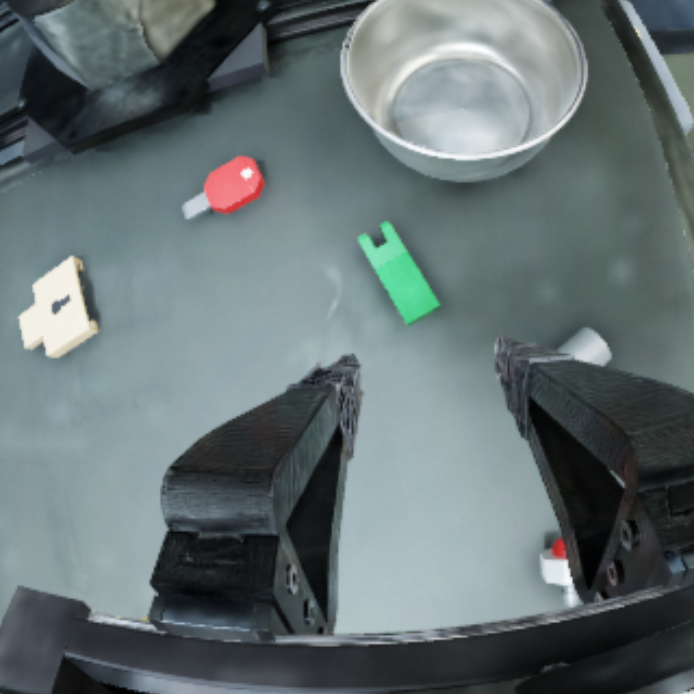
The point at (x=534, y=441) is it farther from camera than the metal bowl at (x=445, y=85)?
No
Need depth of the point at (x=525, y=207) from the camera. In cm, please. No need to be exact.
Approximately 23 cm
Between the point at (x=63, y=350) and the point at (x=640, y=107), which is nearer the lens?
The point at (x=640, y=107)
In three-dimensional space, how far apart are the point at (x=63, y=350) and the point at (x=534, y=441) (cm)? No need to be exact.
Approximately 27 cm
